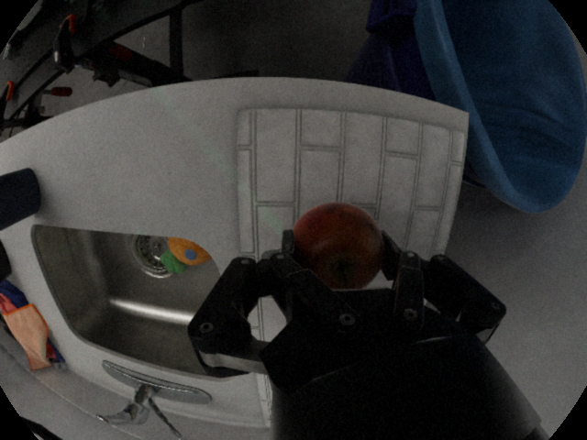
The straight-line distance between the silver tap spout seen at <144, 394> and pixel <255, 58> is 122.2 cm.
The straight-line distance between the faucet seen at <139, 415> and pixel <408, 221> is 49.9 cm.
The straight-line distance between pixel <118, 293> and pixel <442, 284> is 61.2 cm.
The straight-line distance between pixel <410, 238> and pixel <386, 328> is 16.5 cm.
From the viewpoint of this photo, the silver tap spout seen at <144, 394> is 27.6 cm away.
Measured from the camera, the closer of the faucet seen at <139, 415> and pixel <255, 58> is the faucet seen at <139, 415>.
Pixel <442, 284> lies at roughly 12.1 cm from the camera.
